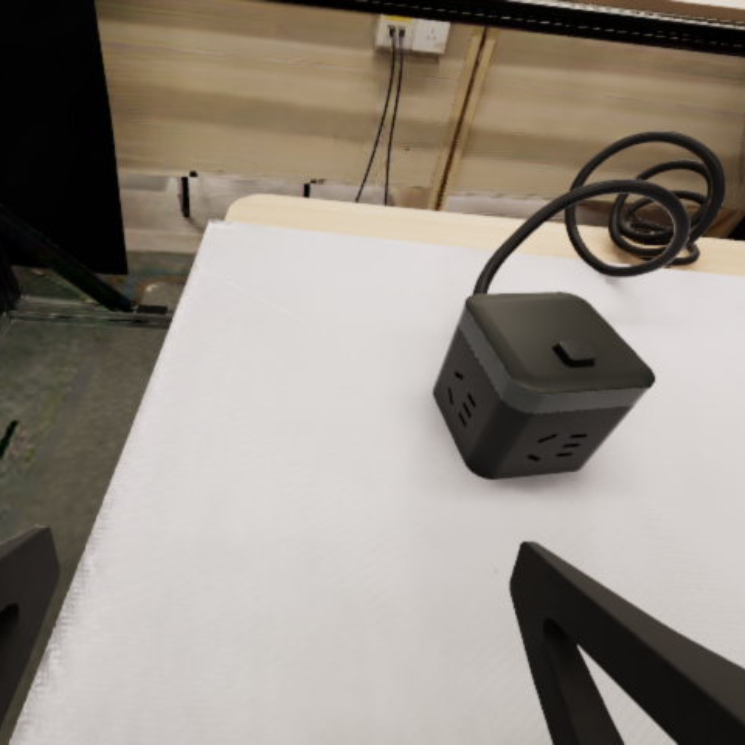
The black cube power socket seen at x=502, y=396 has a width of 0.08 m.
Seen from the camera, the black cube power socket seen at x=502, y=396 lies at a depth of 0.18 m.
